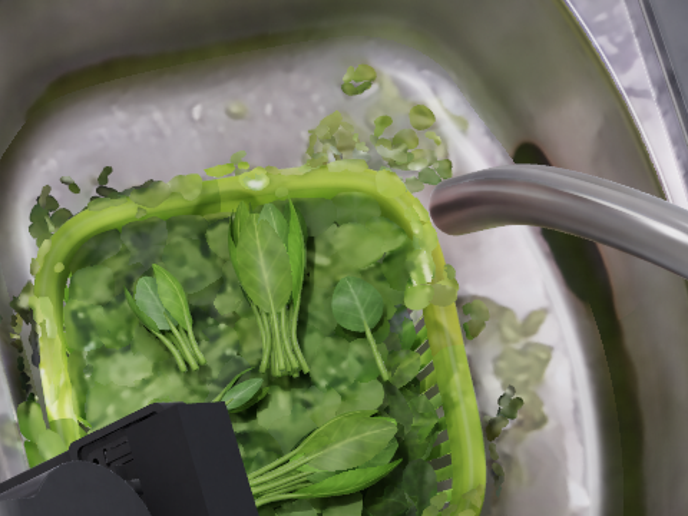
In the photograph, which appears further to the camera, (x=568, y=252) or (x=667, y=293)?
(x=568, y=252)

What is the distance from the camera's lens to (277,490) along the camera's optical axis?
1.38 metres

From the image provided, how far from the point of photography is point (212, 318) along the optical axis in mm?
1433

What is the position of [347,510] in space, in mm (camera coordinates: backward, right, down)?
(-1399, 2, 134)

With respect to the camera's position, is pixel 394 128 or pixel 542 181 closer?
pixel 542 181

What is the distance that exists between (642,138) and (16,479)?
0.49 metres

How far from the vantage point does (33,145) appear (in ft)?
4.99

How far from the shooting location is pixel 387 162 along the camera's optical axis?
154.2cm

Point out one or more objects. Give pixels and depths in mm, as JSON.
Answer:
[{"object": "steel tap spout", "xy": [475, 202], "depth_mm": 1026}, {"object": "green leaf sprig", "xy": [357, 300], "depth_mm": 1422}]

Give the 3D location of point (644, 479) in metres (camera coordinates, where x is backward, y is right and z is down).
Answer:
(-1.478, 0.168, 0.124)

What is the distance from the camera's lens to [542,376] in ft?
4.96

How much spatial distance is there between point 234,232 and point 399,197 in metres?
0.10

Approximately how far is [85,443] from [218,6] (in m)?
0.57

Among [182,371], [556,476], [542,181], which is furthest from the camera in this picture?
[556,476]

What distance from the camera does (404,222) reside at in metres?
1.45

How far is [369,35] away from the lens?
1552 mm

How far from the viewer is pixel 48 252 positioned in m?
1.42

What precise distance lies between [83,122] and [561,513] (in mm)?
354
